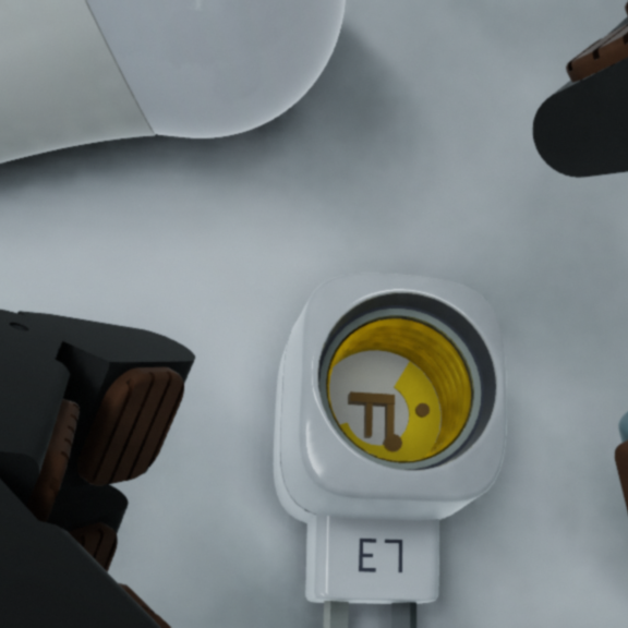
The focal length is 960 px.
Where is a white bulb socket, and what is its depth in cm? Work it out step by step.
Pixel: (375, 457)
Edges: (390, 273), (390, 603)
Size in the image = 603 − 273 = 330 px
Physical size ≈ 6.1 cm
Depth = focal length × physical size / size in the image = 960 × 6.1 / 330 = 17.7 cm
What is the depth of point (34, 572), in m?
0.07
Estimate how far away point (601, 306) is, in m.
0.23
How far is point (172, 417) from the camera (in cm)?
14.2
